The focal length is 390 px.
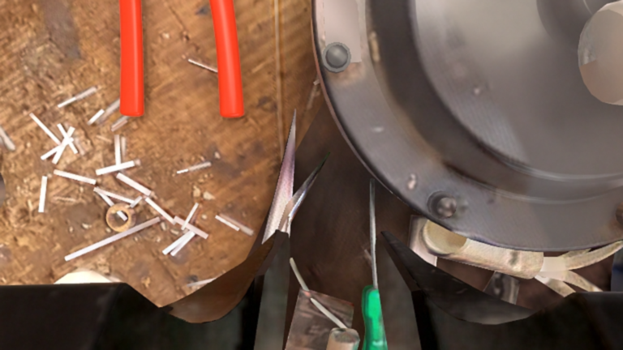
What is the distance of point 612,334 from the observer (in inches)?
1.21

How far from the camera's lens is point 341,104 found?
141 millimetres

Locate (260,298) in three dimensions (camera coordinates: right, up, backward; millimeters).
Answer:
(-12, -29, -89)

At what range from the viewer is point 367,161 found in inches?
5.66

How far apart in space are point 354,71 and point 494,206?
73 millimetres

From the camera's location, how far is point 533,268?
18.2cm

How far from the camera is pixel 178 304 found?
79 millimetres

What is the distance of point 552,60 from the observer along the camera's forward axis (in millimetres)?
121

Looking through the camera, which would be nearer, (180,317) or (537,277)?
(180,317)

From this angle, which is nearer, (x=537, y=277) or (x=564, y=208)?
(x=564, y=208)

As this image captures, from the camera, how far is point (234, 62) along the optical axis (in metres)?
0.182

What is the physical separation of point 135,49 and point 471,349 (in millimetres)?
179

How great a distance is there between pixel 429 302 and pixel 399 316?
0.025 meters

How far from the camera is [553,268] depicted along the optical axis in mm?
193

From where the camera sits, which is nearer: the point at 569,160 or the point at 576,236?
the point at 569,160

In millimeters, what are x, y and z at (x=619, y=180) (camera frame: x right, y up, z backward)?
(107, -2, -134)

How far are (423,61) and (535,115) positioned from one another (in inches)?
1.59
